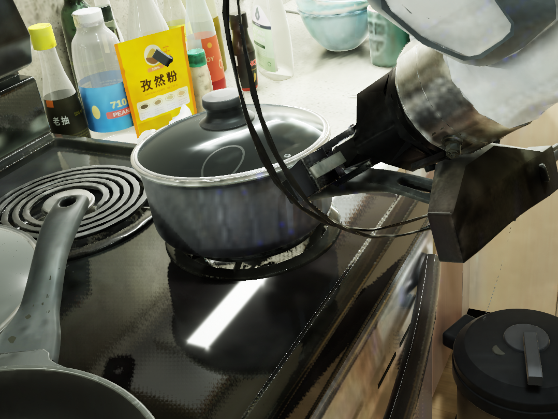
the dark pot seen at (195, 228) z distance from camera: 2.0 feet
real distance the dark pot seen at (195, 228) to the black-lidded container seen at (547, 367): 3.3 feet
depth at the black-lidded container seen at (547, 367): 4.4 feet
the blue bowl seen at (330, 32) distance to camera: 4.5 feet
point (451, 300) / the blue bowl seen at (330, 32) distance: 2.2 feet
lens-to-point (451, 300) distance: 5.3 feet
